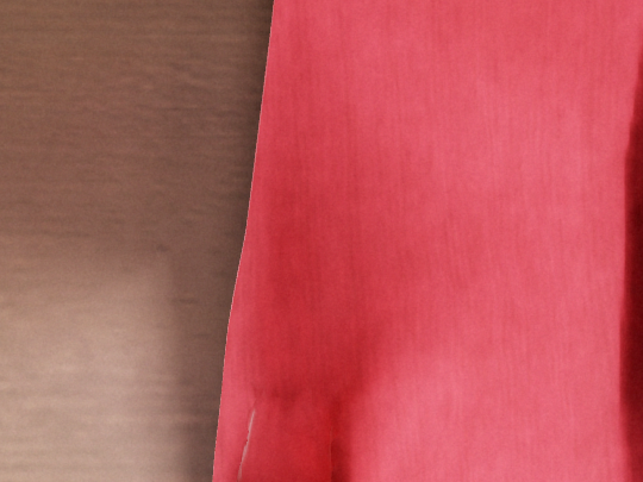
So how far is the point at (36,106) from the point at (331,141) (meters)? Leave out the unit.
0.044

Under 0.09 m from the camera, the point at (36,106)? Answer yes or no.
No.

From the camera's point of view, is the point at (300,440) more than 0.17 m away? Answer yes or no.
No.

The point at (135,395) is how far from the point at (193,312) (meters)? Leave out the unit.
0.015

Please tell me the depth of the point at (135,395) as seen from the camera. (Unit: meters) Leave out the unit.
0.125

